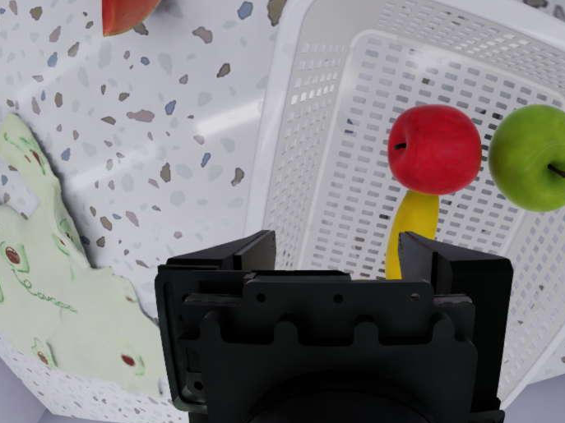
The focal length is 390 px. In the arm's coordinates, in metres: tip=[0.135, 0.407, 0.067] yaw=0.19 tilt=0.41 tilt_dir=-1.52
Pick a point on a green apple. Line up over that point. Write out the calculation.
Green apple: pixel (528, 149)
Going straight down, the gripper lands at: (350, 161)
Offset right in the picture ≈ 0.121 m
Offset up in the picture ≈ 0.041 m
Picture right, in the arm's axes = (cos(yaw), sin(yaw)) = (cos(0.19), sin(0.19)) = (0.982, 0.189)
Picture up, in the arm's axes = (-sin(yaw), cos(yaw)) = (-0.189, 0.982)
Move = offset right × picture right + offset up × picture up = 0.121 × (0.982, 0.189) + 0.041 × (-0.189, 0.982) = (0.111, 0.063) m
Goal = tip + move = (0.135, 0.407) + (0.111, 0.063) = (0.246, 0.470) m
Length of the move = √(0.111² + 0.063²) = 0.128 m
Lined up already (within 0.02 m)? 0.128 ≥ 0.02, so no
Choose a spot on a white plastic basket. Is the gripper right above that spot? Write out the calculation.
White plastic basket: pixel (329, 20)
Going straight down, the gripper lands at: (350, 161)
Offset right in the picture ≈ -0.012 m
Offset up in the picture ≈ 0.114 m
Picture right, in the arm's axes = (cos(yaw), sin(yaw)) = (cos(0.19), sin(0.19)) = (0.982, 0.189)
Picture up, in the arm's axes = (-sin(yaw), cos(yaw)) = (-0.189, 0.982)
Move = offset right × picture right + offset up × picture up = -0.012 × (0.982, 0.189) + 0.114 × (-0.189, 0.982) = (-0.033, 0.110) m
Goal = tip + move = (0.135, 0.407) + (-0.033, 0.110) = (0.102, 0.517) m
Length of the move = √((-0.033)² + 0.110²) = 0.115 m
Lined up (within 0.02 m)? 0.115 ≥ 0.02, so no
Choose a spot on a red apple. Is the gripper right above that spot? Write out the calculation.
Red apple: pixel (446, 160)
Going straight down, the gripper lands at: (350, 161)
Offset right in the picture ≈ 0.065 m
Offset up in the picture ≈ 0.028 m
Picture right, in the arm's axes = (cos(yaw), sin(yaw)) = (cos(0.19), sin(0.19)) = (0.982, 0.189)
Picture up, in the arm's axes = (-sin(yaw), cos(yaw)) = (-0.189, 0.982)
Move = offset right × picture right + offset up × picture up = 0.065 × (0.982, 0.189) + 0.028 × (-0.189, 0.982) = (0.059, 0.040) m
Goal = tip + move = (0.135, 0.407) + (0.059, 0.040) = (0.194, 0.447) m
Length of the move = √(0.059² + 0.040²) = 0.071 m
Lined up (within 0.02 m)? 0.071 ≥ 0.02, so no
